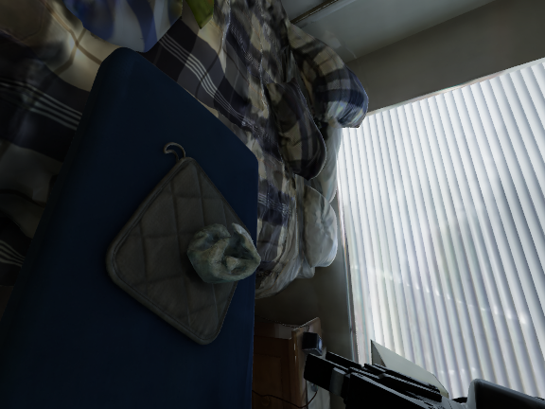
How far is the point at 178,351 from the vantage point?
310mm

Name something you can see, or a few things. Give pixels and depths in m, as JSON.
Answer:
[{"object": "plaid pillow", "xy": [295, 146], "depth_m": 1.184}, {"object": "crumpled cloth", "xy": [210, 255], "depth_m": 0.306}, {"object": "white pillow", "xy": [315, 237], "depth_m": 1.223}]

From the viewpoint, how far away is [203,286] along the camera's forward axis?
35.3 cm

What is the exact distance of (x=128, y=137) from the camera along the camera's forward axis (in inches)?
11.90

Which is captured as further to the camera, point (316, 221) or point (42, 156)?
point (316, 221)

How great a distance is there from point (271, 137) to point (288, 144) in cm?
8.9

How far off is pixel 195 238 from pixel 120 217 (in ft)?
0.338

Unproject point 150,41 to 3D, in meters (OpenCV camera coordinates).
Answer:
(-0.275, -0.367, 0.549)

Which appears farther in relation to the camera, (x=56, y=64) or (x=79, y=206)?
(x=56, y=64)

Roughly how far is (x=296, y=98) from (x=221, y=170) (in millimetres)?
974

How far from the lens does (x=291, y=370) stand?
119.4 centimetres

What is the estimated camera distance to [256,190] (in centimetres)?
55.4

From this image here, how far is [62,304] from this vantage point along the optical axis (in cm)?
21.6

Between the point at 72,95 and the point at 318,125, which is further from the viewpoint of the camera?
the point at 318,125

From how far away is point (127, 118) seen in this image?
306 mm

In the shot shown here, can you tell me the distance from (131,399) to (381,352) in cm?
116.4

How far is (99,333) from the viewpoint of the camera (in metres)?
0.237

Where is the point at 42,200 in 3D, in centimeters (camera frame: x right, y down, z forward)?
(-35.4, -0.7, 36.1)
